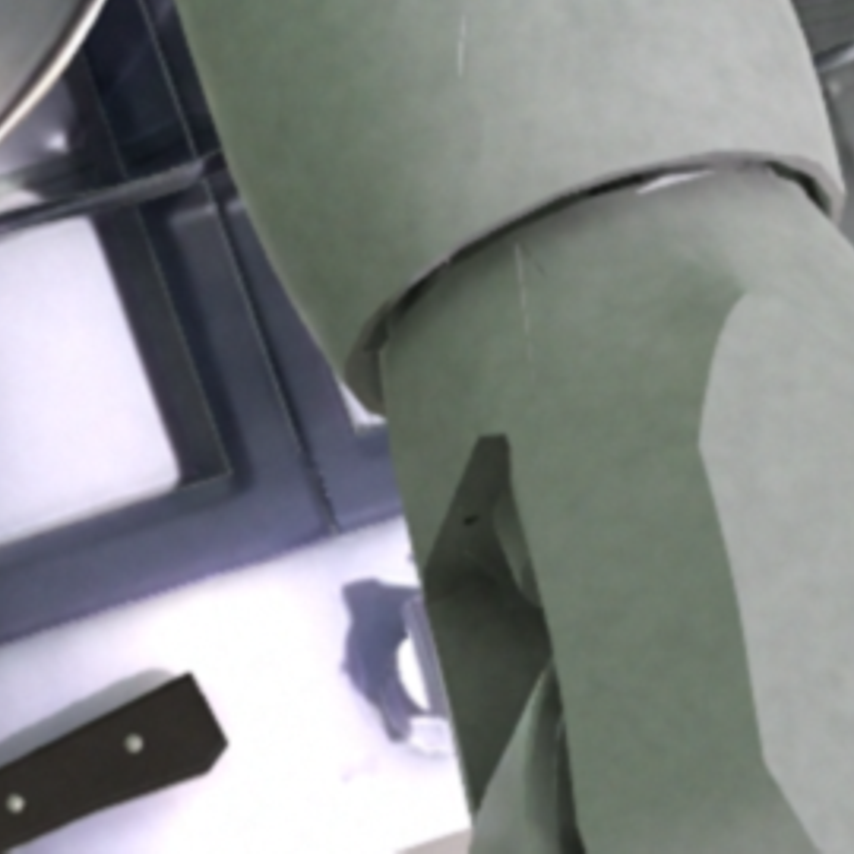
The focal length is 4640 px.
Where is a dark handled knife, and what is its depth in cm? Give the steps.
Location: (166, 719)
Edge pixels: (10, 759), (48, 834)
Size in pixels = √((48 - 10)² + (834 - 759)²) = 84 px
Real size ≈ 2.1 cm
Depth = focal length × real size / size in pixels = 4640 × 2.1 / 84 = 116.0 cm
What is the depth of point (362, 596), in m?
1.207
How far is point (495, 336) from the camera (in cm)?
78.9
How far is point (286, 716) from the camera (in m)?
1.200
